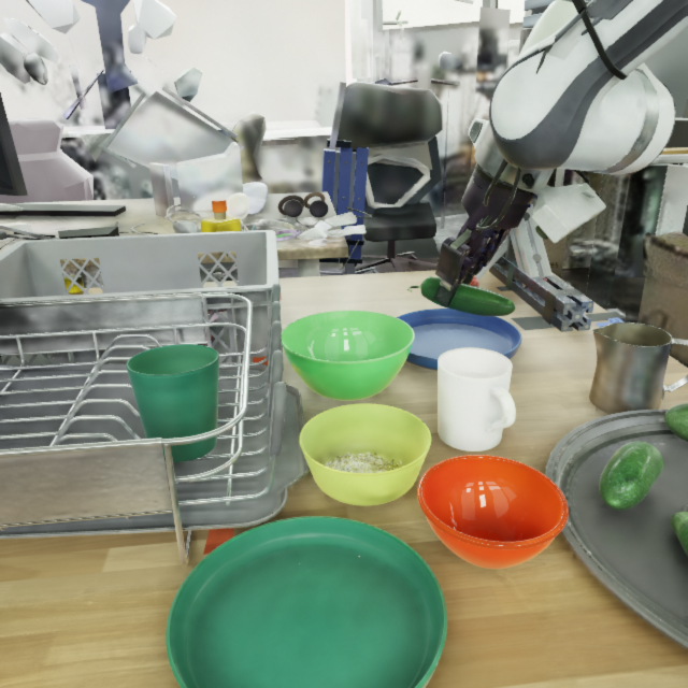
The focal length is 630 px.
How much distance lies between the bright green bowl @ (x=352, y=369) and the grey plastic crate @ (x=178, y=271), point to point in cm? 45.0 cm.
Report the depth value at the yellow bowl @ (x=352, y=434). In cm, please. 62.6 cm.
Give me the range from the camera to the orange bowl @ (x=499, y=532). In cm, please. 51.5 cm.
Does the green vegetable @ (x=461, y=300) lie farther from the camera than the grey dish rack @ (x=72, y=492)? Yes.
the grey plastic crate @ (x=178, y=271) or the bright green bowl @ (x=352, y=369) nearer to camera The bright green bowl.
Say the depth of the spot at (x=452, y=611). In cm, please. 44.5 cm.
